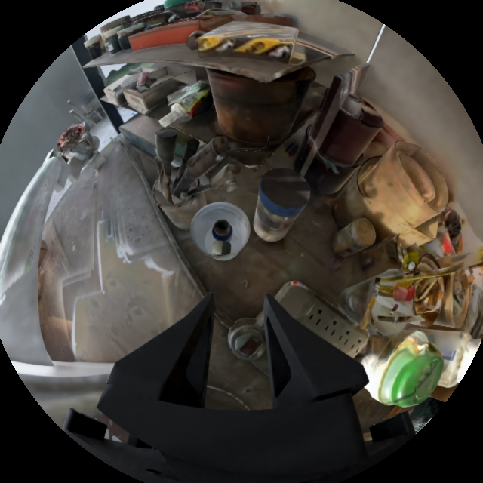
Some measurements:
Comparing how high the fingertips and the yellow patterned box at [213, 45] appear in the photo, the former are lower.
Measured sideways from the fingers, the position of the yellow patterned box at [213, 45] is 1.6 centimeters left.
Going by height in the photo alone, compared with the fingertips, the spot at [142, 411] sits lower.
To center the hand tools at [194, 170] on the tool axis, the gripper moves 3.8 centimeters left and 7.5 centimeters up.
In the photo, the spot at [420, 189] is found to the right of the gripper.
